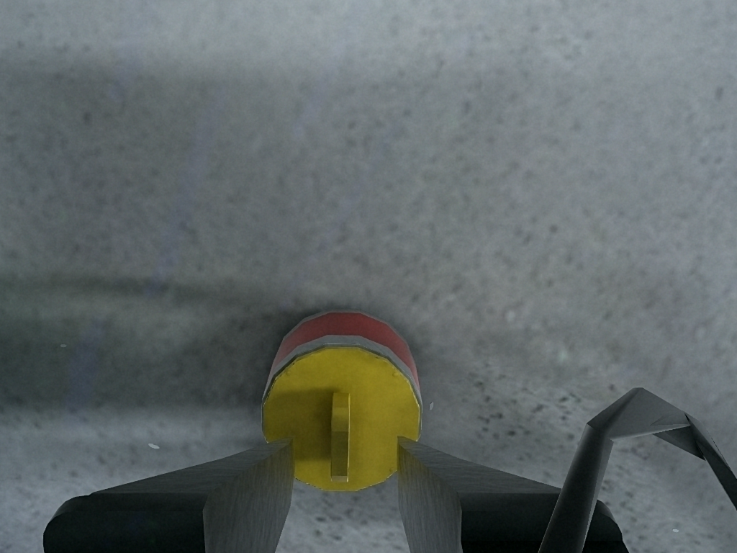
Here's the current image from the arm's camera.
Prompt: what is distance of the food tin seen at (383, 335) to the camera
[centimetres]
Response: 25.1 centimetres.

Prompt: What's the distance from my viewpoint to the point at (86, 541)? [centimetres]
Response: 13.8 centimetres.

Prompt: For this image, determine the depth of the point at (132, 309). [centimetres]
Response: 26.7 centimetres.

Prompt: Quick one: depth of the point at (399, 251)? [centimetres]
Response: 26.2 centimetres.

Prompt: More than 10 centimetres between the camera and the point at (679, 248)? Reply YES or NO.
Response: YES.

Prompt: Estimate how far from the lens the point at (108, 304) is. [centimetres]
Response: 26.6 centimetres.

